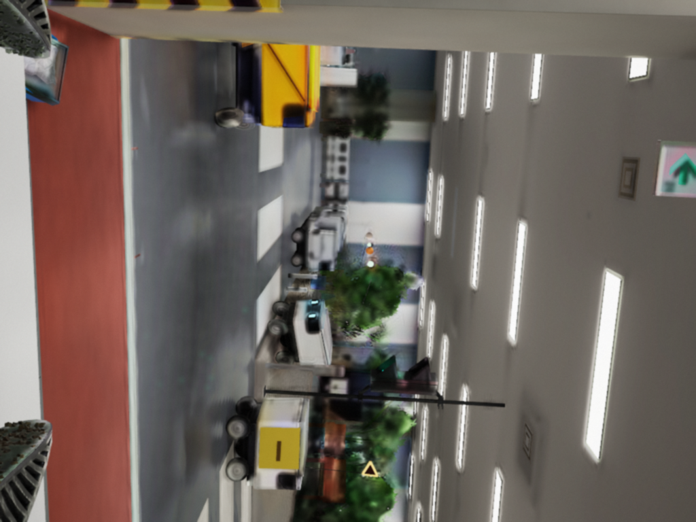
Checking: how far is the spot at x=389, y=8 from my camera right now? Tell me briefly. The depth is 1961 mm.
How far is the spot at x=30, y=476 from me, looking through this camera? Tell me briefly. About 153 mm.
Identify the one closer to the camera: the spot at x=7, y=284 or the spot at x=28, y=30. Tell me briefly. It looks like the spot at x=28, y=30 is nearer.
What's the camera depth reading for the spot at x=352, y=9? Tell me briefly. The depth is 1987 mm.
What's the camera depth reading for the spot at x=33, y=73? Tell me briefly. Around 1910 mm.
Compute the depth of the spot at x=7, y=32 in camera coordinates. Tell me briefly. 151 mm, roughly.
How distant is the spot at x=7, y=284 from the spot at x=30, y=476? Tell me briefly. Approximately 413 mm.
